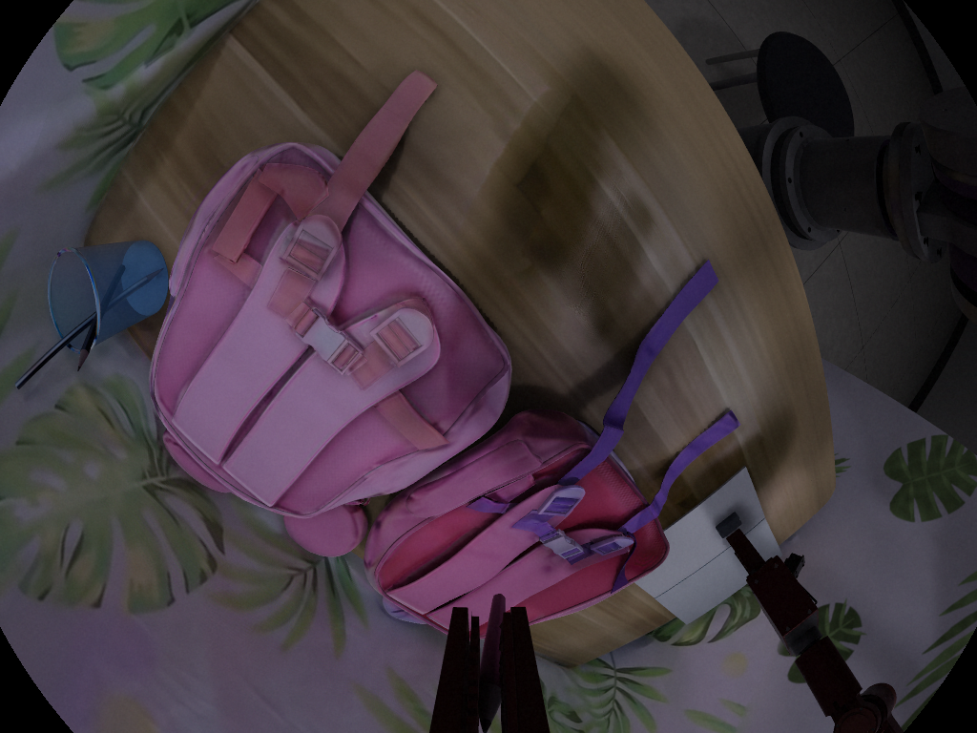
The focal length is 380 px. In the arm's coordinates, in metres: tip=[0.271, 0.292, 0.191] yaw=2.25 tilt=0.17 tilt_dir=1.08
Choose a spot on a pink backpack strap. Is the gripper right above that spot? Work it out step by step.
Pink backpack strap: pixel (372, 148)
Going straight down, the gripper lands at: (470, 360)
Error right in the image: about -0.067 m
Error up in the image: about 0.159 m
Image right, in the arm's axes = (cos(yaw), sin(yaw)) = (cos(2.25), sin(2.25)) = (-0.628, 0.778)
Image up, in the arm's axes = (-sin(yaw), cos(yaw)) = (-0.778, -0.628)
Move = error right * image right + error up * image up = -0.067 * (-0.628, 0.778) + 0.159 * (-0.778, -0.628) = (-0.082, -0.152) m
Target = tip + move = (0.271, 0.292) + (-0.082, -0.152) = (0.189, 0.140) m
Distance to move = sqrt((-0.082)^2 + (-0.152)^2) = 0.173 m
Lined up (within 0.02 m)? 0.173 >= 0.02, so no
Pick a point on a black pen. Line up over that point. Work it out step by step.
Black pen: pixel (78, 327)
Going straight down, the gripper lands at: (470, 360)
Error right in the image: about -0.342 m
Error up in the image: about 0.063 m
Image right, in the arm's axes = (cos(yaw), sin(yaw)) = (cos(2.25), sin(2.25)) = (-0.628, 0.778)
Image up, in the arm's axes = (-sin(yaw), cos(yaw)) = (-0.778, -0.628)
Move = error right * image right + error up * image up = -0.342 * (-0.628, 0.778) + 0.063 * (-0.778, -0.628) = (0.166, -0.306) m
Target = tip + move = (0.271, 0.292) + (0.166, -0.306) = (0.437, -0.014) m
Distance to move = sqrt(0.166^2 + (-0.306)^2) = 0.348 m
Lined up already (within 0.02 m)? 0.348 >= 0.02, so no
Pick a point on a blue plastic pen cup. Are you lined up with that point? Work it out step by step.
Blue plastic pen cup: pixel (76, 286)
Going straight down, the gripper lands at: (470, 360)
Error right in the image: about -0.370 m
Error up in the image: about 0.097 m
Image right, in the arm's axes = (cos(yaw), sin(yaw)) = (cos(2.25), sin(2.25)) = (-0.628, 0.778)
Image up, in the arm's axes = (-sin(yaw), cos(yaw)) = (-0.778, -0.628)
Move = error right * image right + error up * image up = -0.370 * (-0.628, 0.778) + 0.097 * (-0.778, -0.628) = (0.157, -0.349) m
Target = tip + move = (0.271, 0.292) + (0.157, -0.349) = (0.428, -0.057) m
Distance to move = sqrt(0.157^2 + (-0.349)^2) = 0.383 m
Lined up (within 0.02 m)? 0.383 >= 0.02, so no
